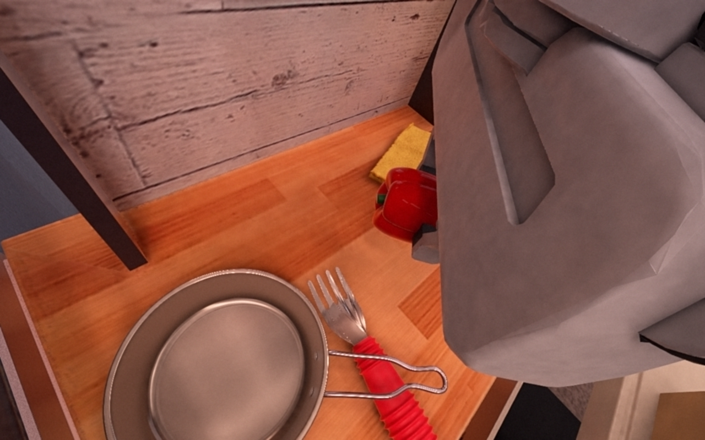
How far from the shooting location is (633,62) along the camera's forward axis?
0.062 m

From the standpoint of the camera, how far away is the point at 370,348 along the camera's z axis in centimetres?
17.6

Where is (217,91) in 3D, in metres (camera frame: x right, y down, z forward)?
(-0.089, -0.085, 0.185)

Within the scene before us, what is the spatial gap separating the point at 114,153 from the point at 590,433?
1.398 feet

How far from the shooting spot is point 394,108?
364 millimetres

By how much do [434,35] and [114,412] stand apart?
38.9 centimetres

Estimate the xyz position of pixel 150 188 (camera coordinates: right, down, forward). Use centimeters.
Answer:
(-14.7, -2.3, 20.5)

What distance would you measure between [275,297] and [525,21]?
0.597 feet

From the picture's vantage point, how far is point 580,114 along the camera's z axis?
0.062 m

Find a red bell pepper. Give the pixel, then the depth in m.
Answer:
(400, 203), 0.157 m

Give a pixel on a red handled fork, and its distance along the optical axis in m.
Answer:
(337, 316), 0.197 m

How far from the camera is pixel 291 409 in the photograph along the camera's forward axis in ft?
0.530

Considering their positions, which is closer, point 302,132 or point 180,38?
point 180,38

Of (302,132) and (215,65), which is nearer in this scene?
(215,65)

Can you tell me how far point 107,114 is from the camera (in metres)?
0.152

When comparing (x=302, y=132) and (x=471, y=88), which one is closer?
(x=471, y=88)

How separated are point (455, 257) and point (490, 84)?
0.071m

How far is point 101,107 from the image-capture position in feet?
0.486

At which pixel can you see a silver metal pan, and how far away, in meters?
(266, 344), 0.177 meters

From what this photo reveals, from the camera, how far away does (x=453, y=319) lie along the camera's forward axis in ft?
0.287
